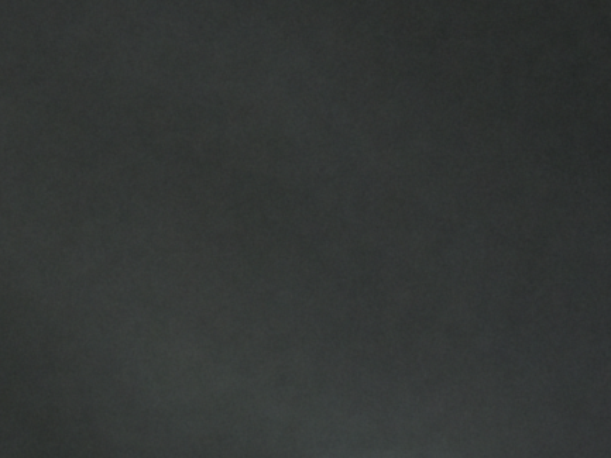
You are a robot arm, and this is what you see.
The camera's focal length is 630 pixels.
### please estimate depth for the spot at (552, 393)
roughly 0.153 m

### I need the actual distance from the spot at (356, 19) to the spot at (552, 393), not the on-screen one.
roughly 0.112 m

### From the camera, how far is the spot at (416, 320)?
roughly 0.150 m

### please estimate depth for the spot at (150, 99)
roughly 0.150 m

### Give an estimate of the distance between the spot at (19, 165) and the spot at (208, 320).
roughly 0.060 m

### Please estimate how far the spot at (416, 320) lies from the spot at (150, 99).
roughly 0.085 m

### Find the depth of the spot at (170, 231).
roughly 0.143 m

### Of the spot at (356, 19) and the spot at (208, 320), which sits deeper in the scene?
the spot at (356, 19)

